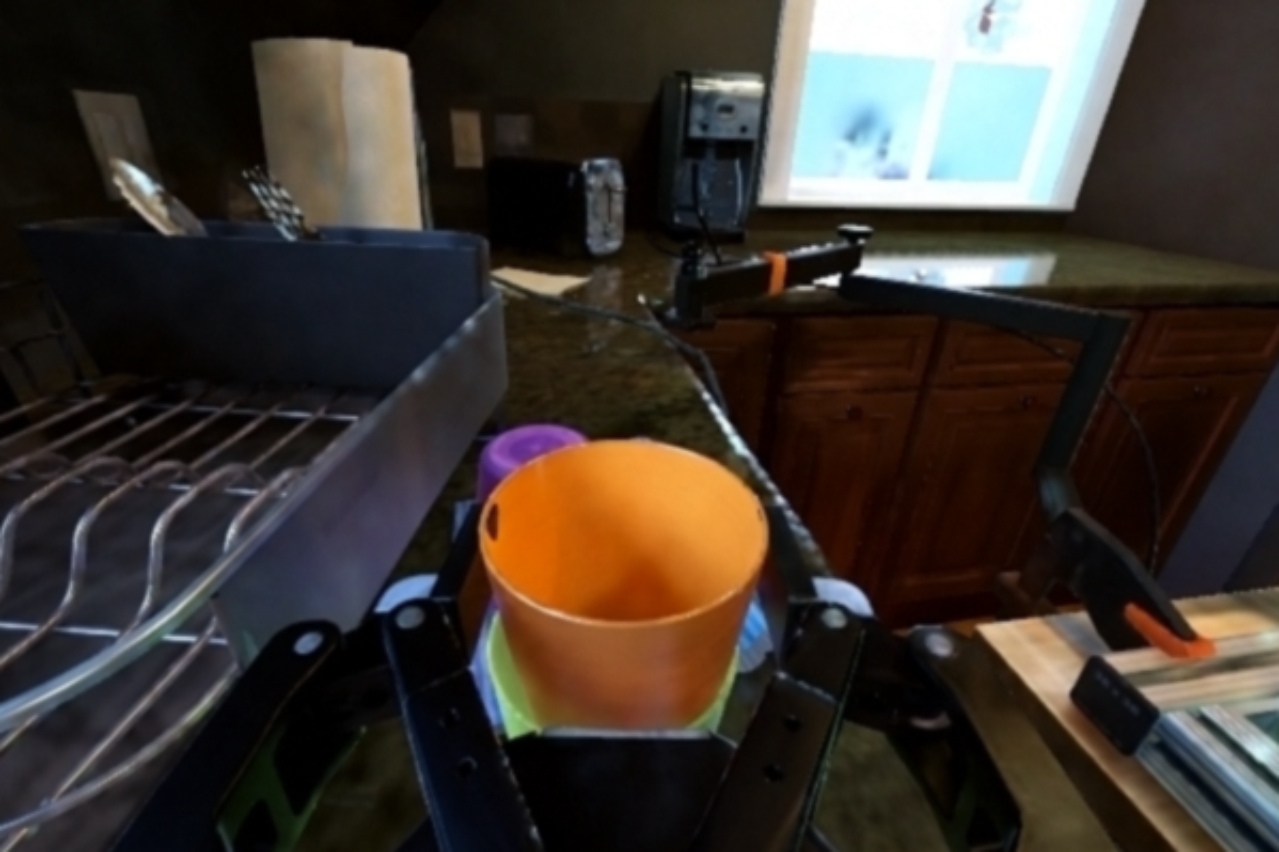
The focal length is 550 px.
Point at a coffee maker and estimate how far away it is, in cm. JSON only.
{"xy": [707, 97], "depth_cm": 115.7}
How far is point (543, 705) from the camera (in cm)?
14.4
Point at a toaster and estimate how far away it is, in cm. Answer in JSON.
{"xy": [560, 195], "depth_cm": 100.1}
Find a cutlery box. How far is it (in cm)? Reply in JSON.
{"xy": [302, 304], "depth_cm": 36.9}
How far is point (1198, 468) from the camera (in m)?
1.317
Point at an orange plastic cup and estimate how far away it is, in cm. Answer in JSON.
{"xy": [650, 628], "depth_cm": 11.6}
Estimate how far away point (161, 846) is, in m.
0.077
